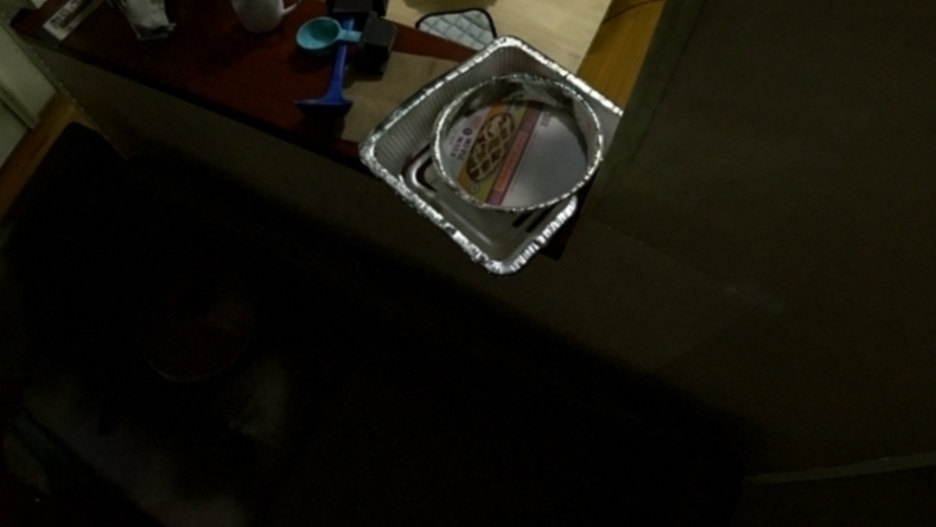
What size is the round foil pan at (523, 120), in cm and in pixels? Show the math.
Physical size ≈ 23.0 cm
Edges: (430, 143), (603, 143)
Size in pixels = 603 - 430 = 173 px
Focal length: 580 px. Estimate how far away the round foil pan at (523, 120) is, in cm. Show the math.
Distance from the camera = focal length * physical size / size in pixels = 580 * 23.0 / 173 = 77.1 cm
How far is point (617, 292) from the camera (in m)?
0.895
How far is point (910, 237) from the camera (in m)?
0.413
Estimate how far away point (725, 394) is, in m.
1.009
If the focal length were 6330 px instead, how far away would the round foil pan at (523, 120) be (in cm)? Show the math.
Distance from the camera = focal length * physical size / size in pixels = 6330 * 23.0 / 173 = 841.6 cm
